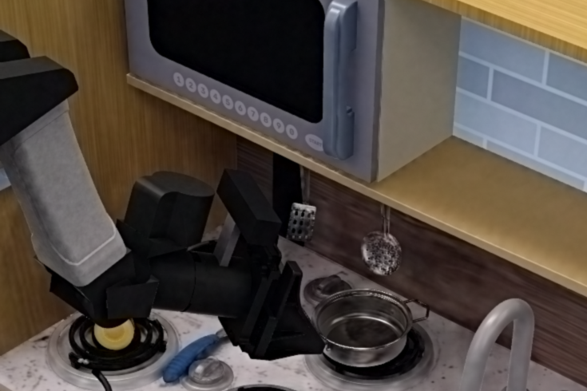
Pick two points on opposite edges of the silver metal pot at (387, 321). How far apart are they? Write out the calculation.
Actual size ~ 9.8 cm
Opposite edges: (311, 317), (406, 336)
Apparent size = sqrt((406 - 311)**2 + (336 - 317)**2) = 97 px
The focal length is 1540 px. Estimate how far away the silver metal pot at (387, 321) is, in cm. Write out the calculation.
Depth = focal length * actual size / apparent size = 1540 * 9.8 / 97 = 155.6 cm
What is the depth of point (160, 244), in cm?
133.6
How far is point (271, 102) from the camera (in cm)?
143.1
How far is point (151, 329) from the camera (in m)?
1.581
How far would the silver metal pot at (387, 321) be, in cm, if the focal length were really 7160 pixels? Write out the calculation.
Depth = focal length * actual size / apparent size = 7160 * 9.8 / 97 = 723.4 cm
